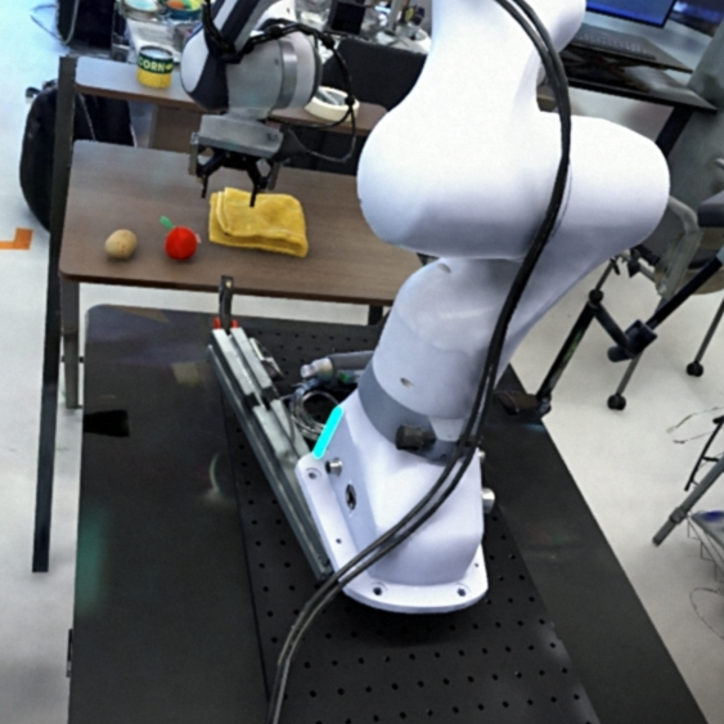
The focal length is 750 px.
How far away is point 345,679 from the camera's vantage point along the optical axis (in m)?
0.647

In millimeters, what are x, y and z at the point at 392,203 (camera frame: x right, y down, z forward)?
(20, -105, 494)

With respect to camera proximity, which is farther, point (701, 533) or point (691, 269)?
point (691, 269)

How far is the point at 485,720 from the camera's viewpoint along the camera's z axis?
659 millimetres

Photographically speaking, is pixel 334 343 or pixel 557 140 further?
pixel 334 343

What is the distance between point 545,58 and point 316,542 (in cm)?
45.8

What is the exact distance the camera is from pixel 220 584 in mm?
692

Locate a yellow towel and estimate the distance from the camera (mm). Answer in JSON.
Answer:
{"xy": [270, 228], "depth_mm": 1304}

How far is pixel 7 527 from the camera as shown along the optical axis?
4.987 ft

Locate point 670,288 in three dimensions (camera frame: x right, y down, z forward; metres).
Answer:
(0.904, -0.216, 2.241)

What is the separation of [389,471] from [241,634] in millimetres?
197

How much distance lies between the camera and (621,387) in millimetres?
2435

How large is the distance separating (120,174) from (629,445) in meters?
1.723

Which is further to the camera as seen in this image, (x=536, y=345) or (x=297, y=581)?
(x=536, y=345)

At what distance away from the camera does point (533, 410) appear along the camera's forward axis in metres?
1.035

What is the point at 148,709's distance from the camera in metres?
0.589

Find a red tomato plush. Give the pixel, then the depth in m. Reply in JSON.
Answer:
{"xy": [185, 246], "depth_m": 1.163}

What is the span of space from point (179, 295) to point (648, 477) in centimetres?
151.3

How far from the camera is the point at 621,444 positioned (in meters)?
2.341
